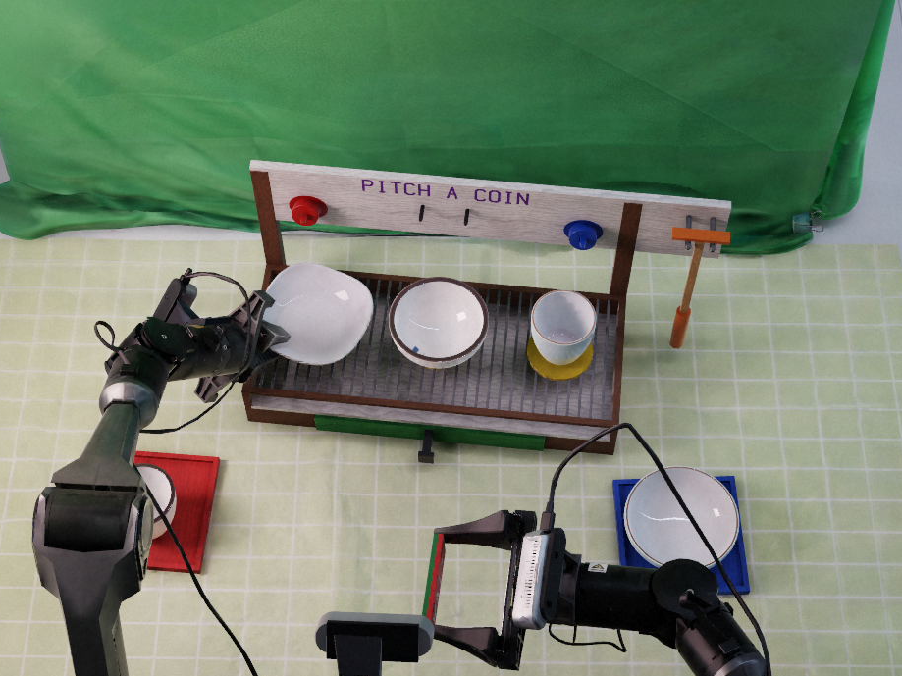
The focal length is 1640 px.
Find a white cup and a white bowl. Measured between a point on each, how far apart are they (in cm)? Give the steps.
White cup: at (551, 318), depth ≈ 188.5 cm
White bowl: at (439, 311), depth ≈ 190.5 cm
Offset in the image plane ≈ 12.9 cm
Depth offset = 190.5 - 188.5 = 2.0 cm
Straight-line distance = √(offset in the image plane² + depth offset²) = √(12.9² + 2.0²) = 13.1 cm
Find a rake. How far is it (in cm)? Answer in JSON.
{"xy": [701, 234], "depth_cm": 176.6}
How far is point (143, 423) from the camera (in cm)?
159.8
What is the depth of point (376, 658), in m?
1.22
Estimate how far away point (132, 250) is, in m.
2.05
